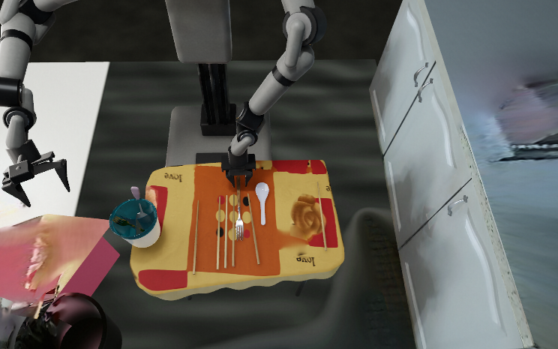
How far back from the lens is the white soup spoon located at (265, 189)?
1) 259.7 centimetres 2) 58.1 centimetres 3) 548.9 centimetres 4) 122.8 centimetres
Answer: 4) 122.8 centimetres
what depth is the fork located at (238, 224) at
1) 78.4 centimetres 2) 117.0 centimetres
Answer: 2) 117.0 centimetres
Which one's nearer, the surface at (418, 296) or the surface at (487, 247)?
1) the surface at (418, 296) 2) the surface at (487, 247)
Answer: 2) the surface at (487, 247)
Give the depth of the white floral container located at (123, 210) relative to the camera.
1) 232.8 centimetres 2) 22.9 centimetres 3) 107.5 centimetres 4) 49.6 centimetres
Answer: 3) 107.5 centimetres
